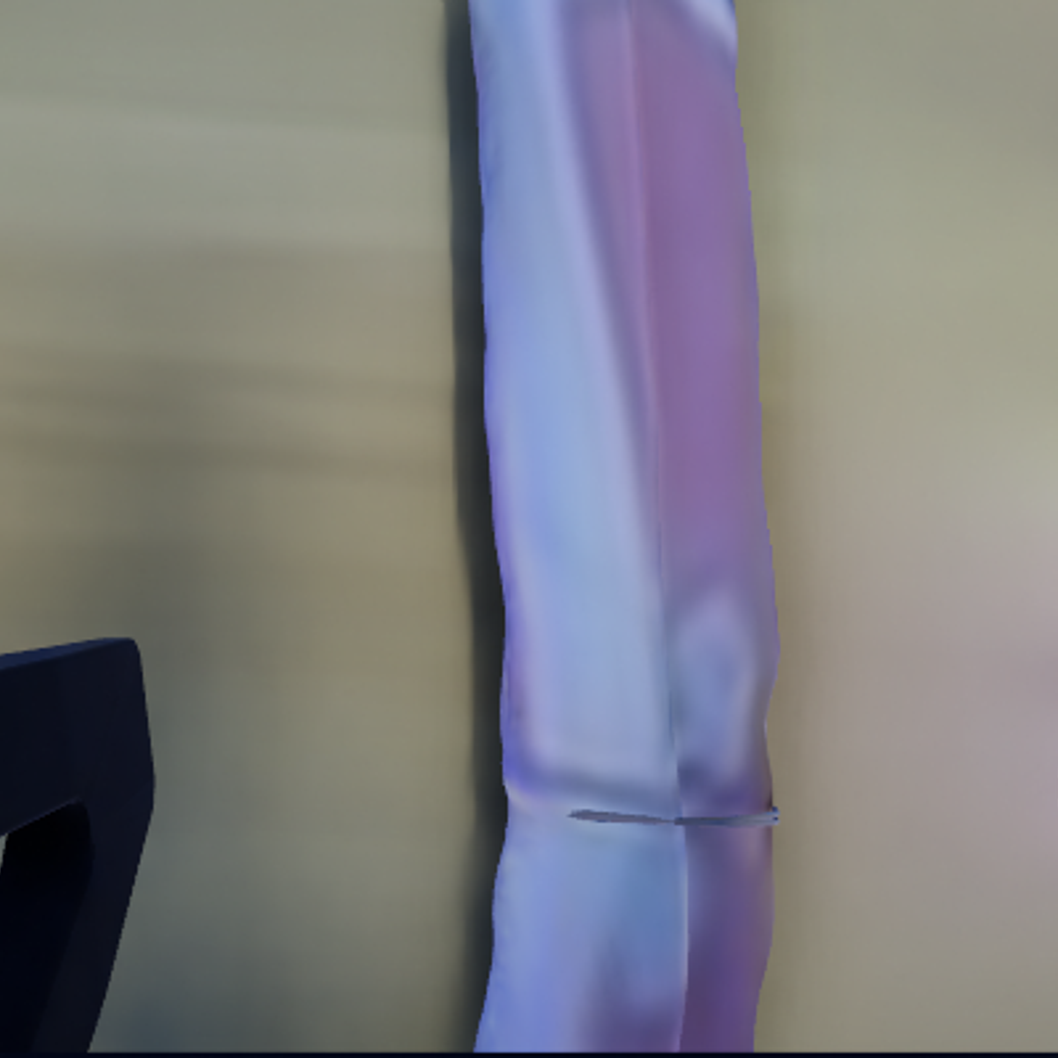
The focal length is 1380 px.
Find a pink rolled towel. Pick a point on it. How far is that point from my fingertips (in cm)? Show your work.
Where the fingertips would meet: at (608, 717), depth ≈ 10.7 cm
Pink rolled towel: at (585, 215), depth ≈ 18.0 cm
Ahead = object depth − fingertip depth = 18.0 − 10.7 = 7.3 cm
Right of the fingertips ≈ 0.0 cm
Down from the fingertips ≈ -5.5 cm
Total distance = √(ahead² + right² + down²) = √(7.3² + 0.0² + (-5.5)²) = 9.1 cm
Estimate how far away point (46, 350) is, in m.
0.22
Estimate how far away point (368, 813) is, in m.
0.21
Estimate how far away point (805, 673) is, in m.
0.21
